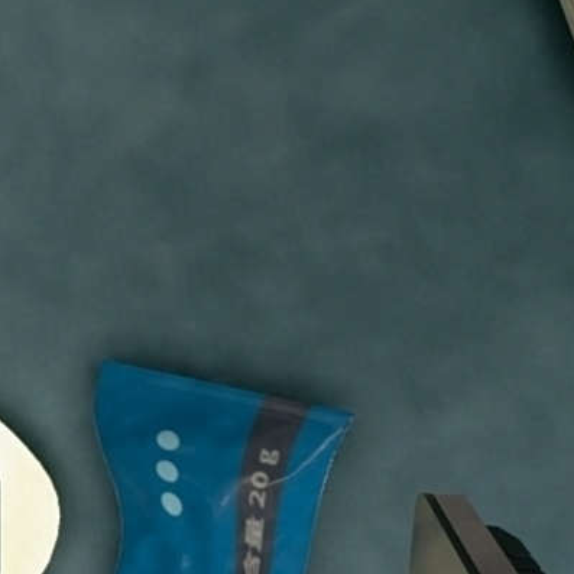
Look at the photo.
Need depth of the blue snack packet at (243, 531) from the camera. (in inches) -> 8.6 inches.
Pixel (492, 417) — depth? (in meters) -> I'd say 0.235 meters.
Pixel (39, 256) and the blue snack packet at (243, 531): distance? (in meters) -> Somewhere around 0.083 meters.
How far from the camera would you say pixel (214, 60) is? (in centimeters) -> Depth: 22.4 centimeters.
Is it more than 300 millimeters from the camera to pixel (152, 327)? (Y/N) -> N
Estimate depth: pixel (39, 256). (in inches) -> 8.9 inches or so.
